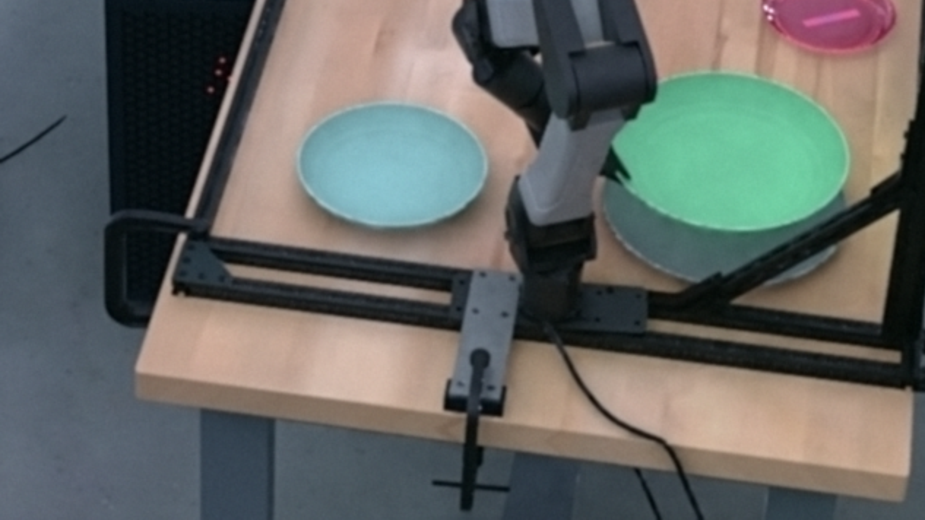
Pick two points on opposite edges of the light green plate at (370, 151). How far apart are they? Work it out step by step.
Physical size ≈ 19.9 cm
Opposite edges: (297, 166), (486, 166)
Size in pixels = 486 - 297 = 189 px
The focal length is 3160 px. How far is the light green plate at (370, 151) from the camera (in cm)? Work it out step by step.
Distance from the camera = focal length × physical size / size in pixels = 3160 × 19.9 / 189 = 332.7 cm
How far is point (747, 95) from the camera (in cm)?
342.8
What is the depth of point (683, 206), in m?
3.30
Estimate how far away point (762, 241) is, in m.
3.34
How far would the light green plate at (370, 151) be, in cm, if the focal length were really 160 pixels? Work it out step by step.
Distance from the camera = focal length × physical size / size in pixels = 160 × 19.9 / 189 = 16.8 cm
